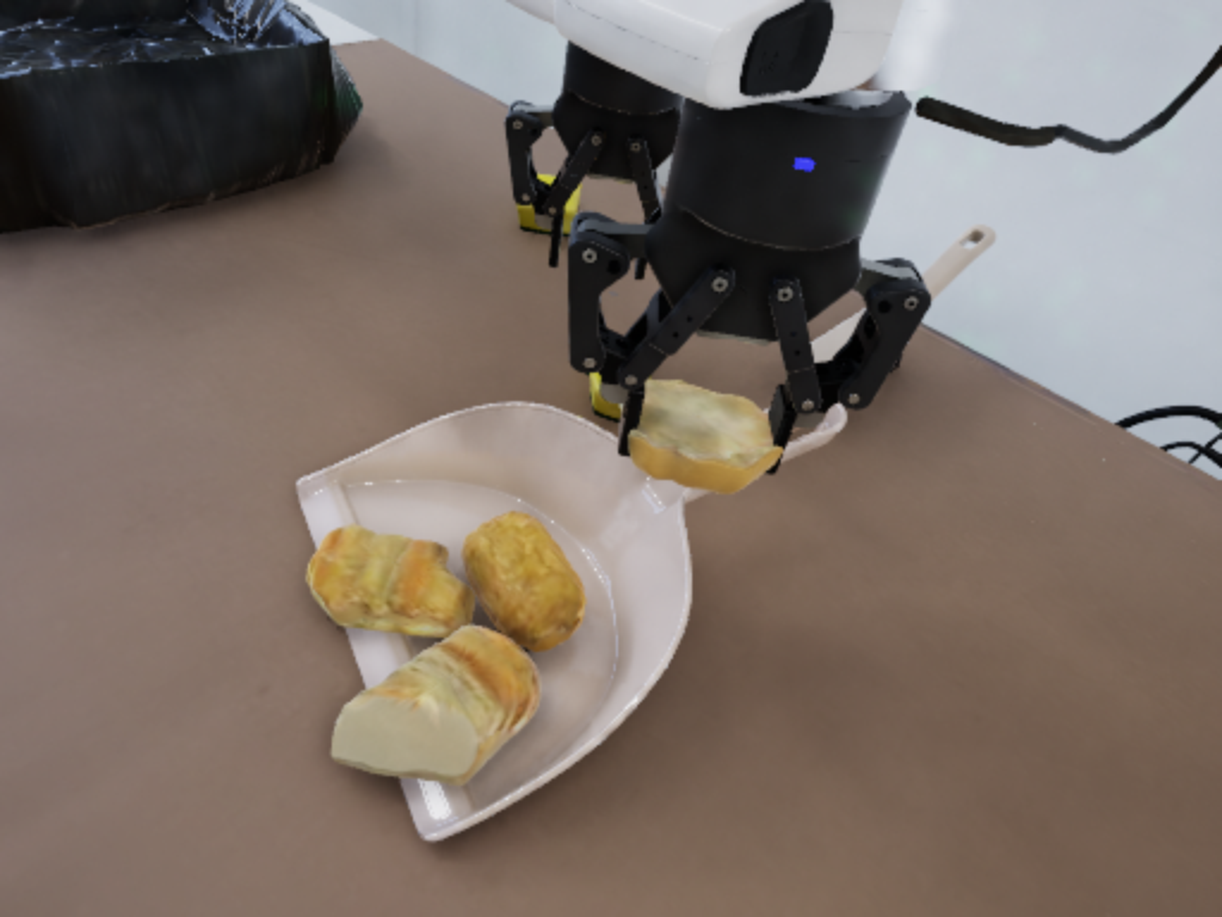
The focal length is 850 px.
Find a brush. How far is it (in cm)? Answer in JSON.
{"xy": [955, 251], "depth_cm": 70.5}
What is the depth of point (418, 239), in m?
0.728
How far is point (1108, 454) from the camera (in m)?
0.642
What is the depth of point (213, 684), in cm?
39.8
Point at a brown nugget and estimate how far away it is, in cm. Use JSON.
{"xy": [535, 564], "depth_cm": 42.6}
